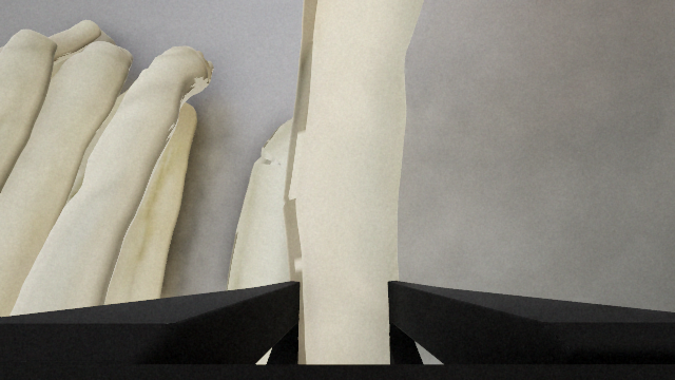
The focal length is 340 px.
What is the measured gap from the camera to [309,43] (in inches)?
4.22

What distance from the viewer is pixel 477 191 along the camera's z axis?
0.640ft

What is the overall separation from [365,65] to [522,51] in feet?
0.585

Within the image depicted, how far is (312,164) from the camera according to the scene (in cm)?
9.8

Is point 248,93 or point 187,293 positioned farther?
point 248,93

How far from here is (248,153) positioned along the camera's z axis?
0.689ft

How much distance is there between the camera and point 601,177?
0.195m

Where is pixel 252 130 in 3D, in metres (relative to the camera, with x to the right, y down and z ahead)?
(-0.053, -0.037, 0.216)

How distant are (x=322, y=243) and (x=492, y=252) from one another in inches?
5.00

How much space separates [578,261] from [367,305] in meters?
0.150

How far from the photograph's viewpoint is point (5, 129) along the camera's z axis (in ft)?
0.528

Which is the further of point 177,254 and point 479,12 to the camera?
point 479,12

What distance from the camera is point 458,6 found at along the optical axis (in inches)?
9.64

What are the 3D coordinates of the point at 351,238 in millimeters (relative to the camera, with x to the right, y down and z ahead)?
(4, 13, 92)

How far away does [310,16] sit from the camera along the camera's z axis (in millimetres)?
107

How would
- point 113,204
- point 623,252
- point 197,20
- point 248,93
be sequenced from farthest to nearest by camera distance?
point 197,20 > point 248,93 > point 623,252 > point 113,204

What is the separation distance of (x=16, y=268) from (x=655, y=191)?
326mm

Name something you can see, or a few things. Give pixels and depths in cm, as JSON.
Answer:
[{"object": "white dough rope", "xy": [74, 264], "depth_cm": 13.7}]
